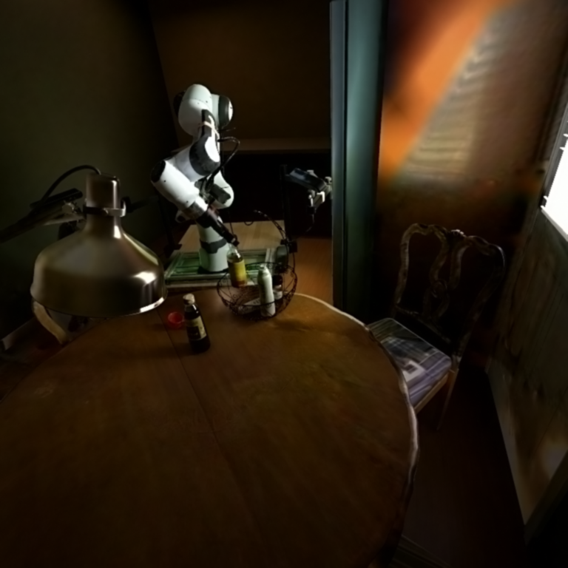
Q1. The lamp near <125, 273>: more than 10 in from the lens or not? Yes or no?
A1. Yes

Q2. Say whether the spot at pixel <176, 542> is located less than 20 in from the camera that shot this. Yes or no?
A2. No

Q3. 120 in — is the dark wire basket near <232, 310> closer than that to the camera? Yes or no?
A3. Yes

